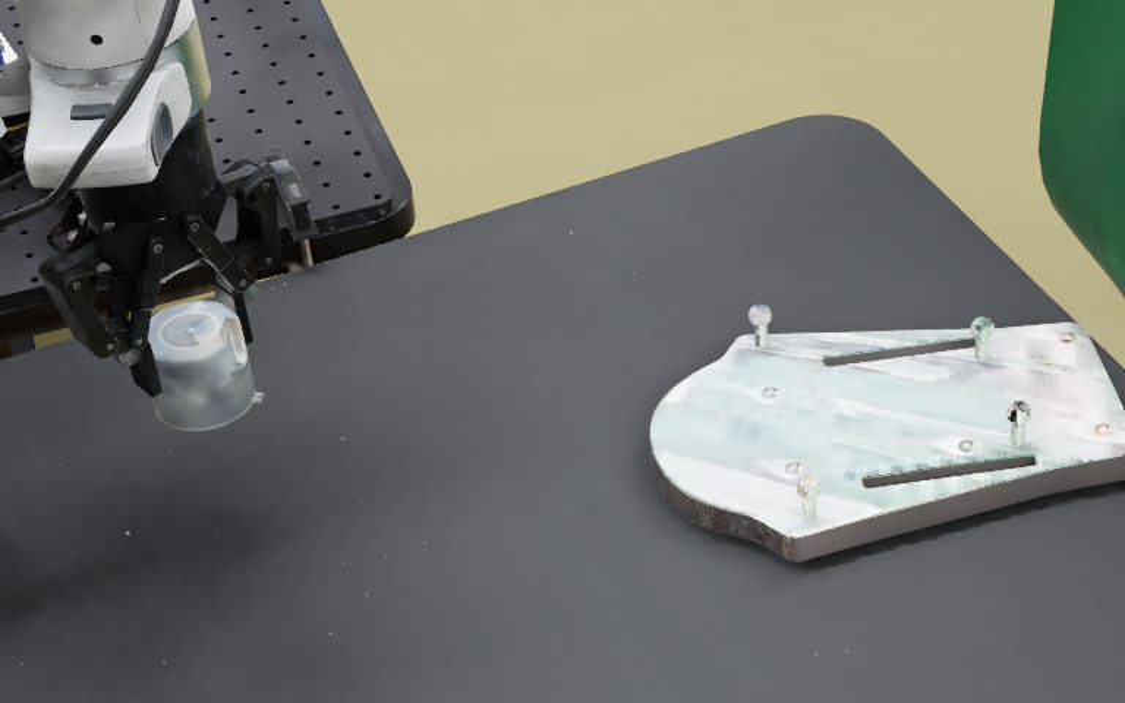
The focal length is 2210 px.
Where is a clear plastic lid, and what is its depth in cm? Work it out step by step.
Location: (194, 356)
Edge pixels: (178, 304), (216, 427)
Span in pixels = √((216 - 178)² + (427 - 304)²) = 129 px
Actual span ≈ 7.5 cm
Distance from the camera = focal length · actual span / span in pixels = 2210 · 7.5 / 129 = 128.5 cm
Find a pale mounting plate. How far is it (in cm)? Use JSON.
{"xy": [919, 410], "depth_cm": 130.8}
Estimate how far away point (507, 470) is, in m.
1.33
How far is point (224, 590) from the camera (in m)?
1.27
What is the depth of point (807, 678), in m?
1.18
